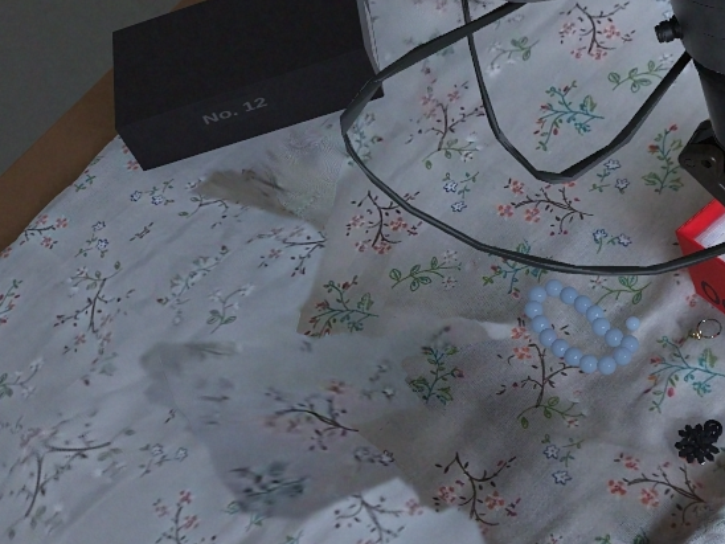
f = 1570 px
viewer distance to the light blue bead bracelet seen at (x=589, y=362) = 90.8 cm
sensor-to-black flower ring seen at (x=703, y=440) distance = 85.6 cm
the black box seen at (x=196, y=82) distance from viewpoint = 110.2 cm
depth of the point at (x=675, y=20) = 68.7 cm
camera range to the point at (x=487, y=99) = 73.8 cm
